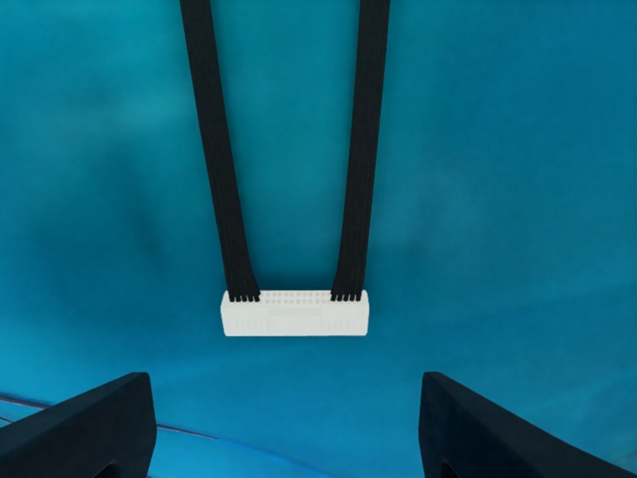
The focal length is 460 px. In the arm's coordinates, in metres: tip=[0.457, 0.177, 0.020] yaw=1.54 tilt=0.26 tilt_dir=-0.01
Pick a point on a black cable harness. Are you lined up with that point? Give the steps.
Black cable harness: pixel (235, 232)
Where the gripper would land: (292, 318)
Gap right in the picture ≈ -0.010 m
Gap up in the picture ≈ 0.024 m
Picture right, in the arm's axes = (cos(yaw), sin(yaw)) = (cos(1.54), sin(1.54)) = (0.031, 1.000)
Picture up, in the arm's axes = (-sin(yaw), cos(yaw)) = (-1.000, 0.031)
Move = gap right × picture right + gap up × picture up = -0.010 × (0.031, 1.000) + 0.024 × (-1.000, 0.031) = (-0.024, -0.009) m
Target = tip + move = (0.457, 0.177) + (-0.024, -0.009) = (0.433, 0.168) m
Distance to move = √((-0.024)² + (-0.009)²) = 0.026 m
Lined up (within 0.02 m)? 0.026 ≥ 0.02, so no
